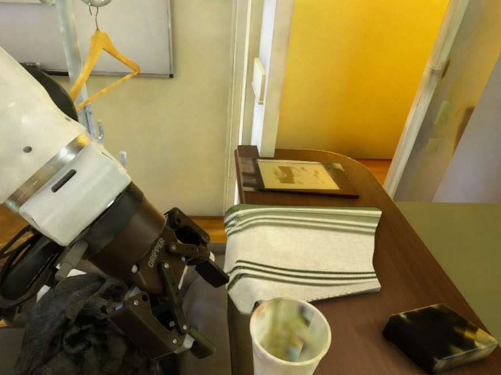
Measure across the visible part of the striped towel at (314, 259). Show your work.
Physical size ≈ 25.9 cm
Endpoints: (225, 259), (372, 260)
Apparent size = sqrt((372 - 225)^2 + (260 - 259)^2) = 147 px
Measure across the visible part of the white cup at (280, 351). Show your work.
Physical size ≈ 8.1 cm
Endpoints: (253, 354), (329, 347)
Apparent size = sqrt((329 - 253)^2 + (354 - 347)^2) = 76 px
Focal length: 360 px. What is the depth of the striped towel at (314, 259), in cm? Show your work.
Distance from the camera = focal length * physical size / apparent size = 360 * 25.9 / 147 = 63.4 cm
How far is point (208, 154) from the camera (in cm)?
221.5
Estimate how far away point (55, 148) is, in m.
0.257
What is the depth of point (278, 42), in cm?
77.9
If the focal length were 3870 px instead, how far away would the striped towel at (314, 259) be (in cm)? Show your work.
Distance from the camera = focal length * physical size / apparent size = 3870 * 25.9 / 147 = 681.9 cm
